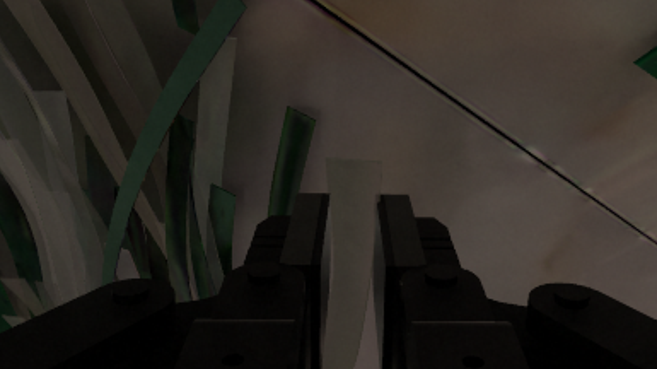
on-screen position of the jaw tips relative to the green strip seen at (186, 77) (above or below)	below
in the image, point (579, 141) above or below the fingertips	above
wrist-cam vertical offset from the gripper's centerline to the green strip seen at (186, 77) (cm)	up: 2.2
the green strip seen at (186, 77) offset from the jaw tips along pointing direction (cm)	7.0
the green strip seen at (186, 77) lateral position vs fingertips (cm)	left: 4.6
